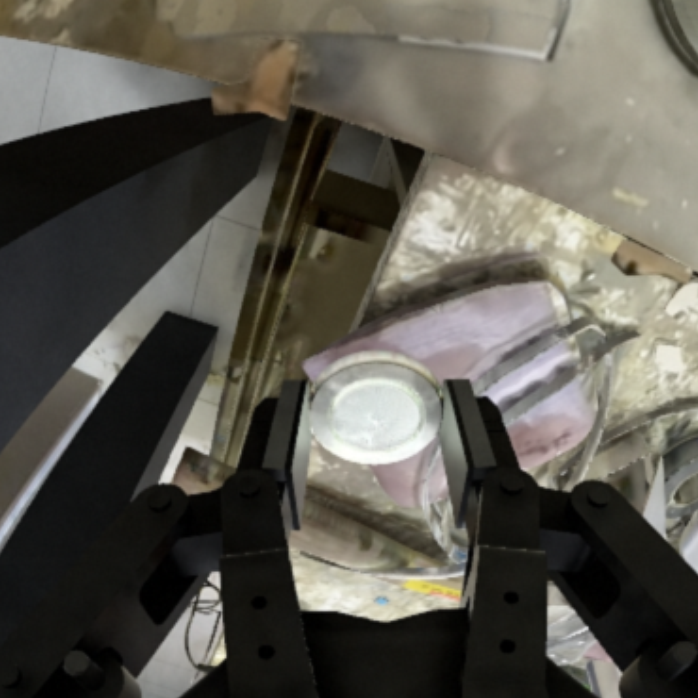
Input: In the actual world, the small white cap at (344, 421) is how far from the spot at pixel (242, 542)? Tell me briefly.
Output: I'd say 2 in.
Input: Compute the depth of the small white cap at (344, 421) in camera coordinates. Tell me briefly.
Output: It's about 5 in away.
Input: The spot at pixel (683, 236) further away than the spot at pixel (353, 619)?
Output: yes
